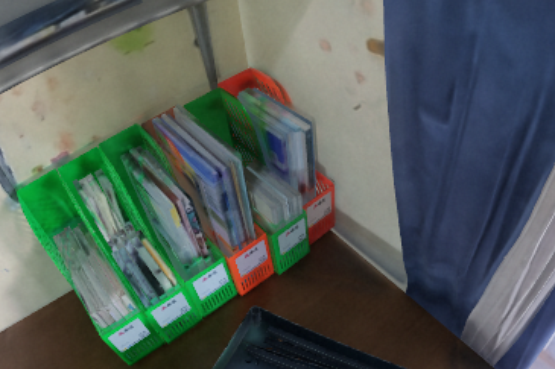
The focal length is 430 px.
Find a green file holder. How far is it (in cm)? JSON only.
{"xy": [206, 292], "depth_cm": 83.7}
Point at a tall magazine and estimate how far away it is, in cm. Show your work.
Position in the image: (181, 149)
Endpoints: (174, 132), (238, 245)
Size in pixels = sqrt((238 - 174)^2 + (245 - 132)^2) = 130 px
True size: about 25.5 cm
Depth = focal length * true size / size in pixels = 430 * 25.5 / 130 = 84.3 cm
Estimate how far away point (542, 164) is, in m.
0.373
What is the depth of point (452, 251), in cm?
61.2
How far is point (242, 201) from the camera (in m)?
0.802
